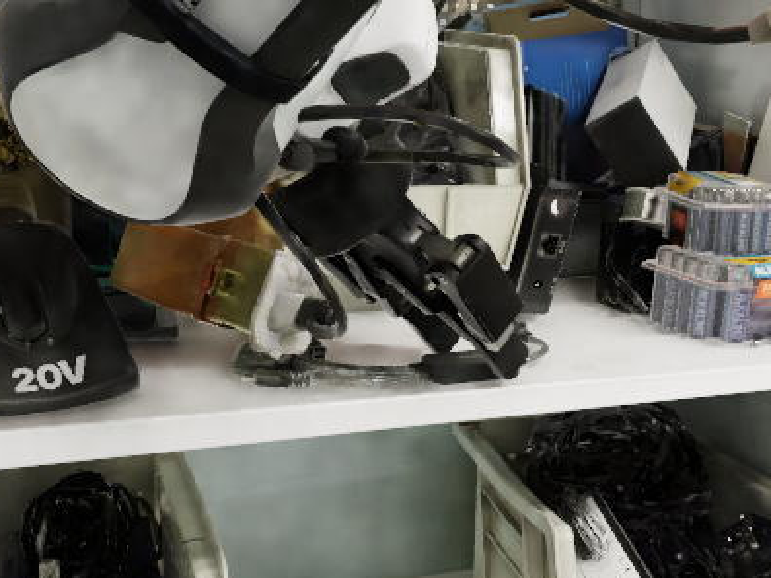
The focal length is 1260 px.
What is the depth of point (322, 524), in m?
1.110
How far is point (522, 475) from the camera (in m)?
1.050
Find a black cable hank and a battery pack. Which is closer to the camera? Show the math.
Black cable hank: pixel (100, 549), depth ≈ 86.3 cm
Battery pack: pixel (731, 302), depth ≈ 77.7 cm
Depths: 77.7 < 86.3
Answer: battery pack
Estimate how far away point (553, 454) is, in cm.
101.8
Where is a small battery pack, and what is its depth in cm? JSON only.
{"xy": [733, 216], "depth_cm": 78.5}
